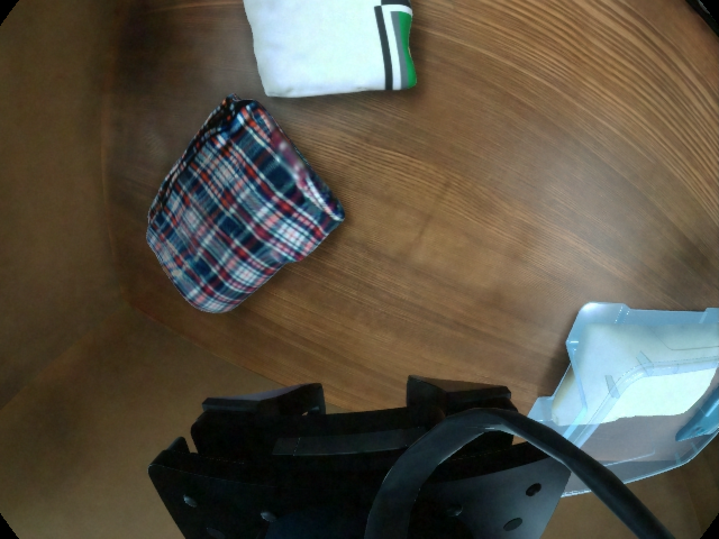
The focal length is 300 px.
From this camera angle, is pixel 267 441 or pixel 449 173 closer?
pixel 267 441

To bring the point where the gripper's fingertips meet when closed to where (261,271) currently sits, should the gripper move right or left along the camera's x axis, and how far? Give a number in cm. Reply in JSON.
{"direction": "left", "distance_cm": 11.0}

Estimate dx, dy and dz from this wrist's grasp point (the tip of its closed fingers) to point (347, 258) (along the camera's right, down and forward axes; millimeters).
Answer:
(-16, -76, 174)

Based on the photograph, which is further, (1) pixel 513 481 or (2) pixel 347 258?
(2) pixel 347 258

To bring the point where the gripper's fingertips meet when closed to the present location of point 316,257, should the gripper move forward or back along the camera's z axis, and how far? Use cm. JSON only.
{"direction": "forward", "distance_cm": 18.2}

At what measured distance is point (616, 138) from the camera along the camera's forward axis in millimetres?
199

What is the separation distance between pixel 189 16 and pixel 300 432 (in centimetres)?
41.3

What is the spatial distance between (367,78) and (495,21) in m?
0.135

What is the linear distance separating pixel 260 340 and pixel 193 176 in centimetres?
25.1

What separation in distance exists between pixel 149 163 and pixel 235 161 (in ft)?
0.583

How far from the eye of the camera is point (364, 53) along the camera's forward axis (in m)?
0.197

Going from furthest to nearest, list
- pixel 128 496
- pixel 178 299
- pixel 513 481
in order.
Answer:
1. pixel 178 299
2. pixel 128 496
3. pixel 513 481

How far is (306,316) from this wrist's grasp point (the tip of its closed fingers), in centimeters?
23.6

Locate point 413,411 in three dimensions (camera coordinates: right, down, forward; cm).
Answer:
(1.4, 3.6, 6.8)

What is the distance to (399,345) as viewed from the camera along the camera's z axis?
366mm

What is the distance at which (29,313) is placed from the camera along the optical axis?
254 millimetres

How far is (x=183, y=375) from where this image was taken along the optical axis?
41.4 centimetres

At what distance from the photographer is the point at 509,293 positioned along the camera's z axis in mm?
302

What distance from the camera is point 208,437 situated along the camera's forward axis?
67mm

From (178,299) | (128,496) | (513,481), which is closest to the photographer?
(513,481)

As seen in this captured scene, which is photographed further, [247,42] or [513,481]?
[247,42]

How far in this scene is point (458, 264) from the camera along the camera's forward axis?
0.300m

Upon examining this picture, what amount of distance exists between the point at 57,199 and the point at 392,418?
520 millimetres

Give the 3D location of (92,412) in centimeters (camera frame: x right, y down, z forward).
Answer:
(-40.2, 21.6, 28.5)

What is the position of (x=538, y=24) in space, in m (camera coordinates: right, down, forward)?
(0.163, -0.223, 0.172)

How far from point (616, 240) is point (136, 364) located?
70.3cm

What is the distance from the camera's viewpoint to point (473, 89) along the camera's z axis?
0.720 ft
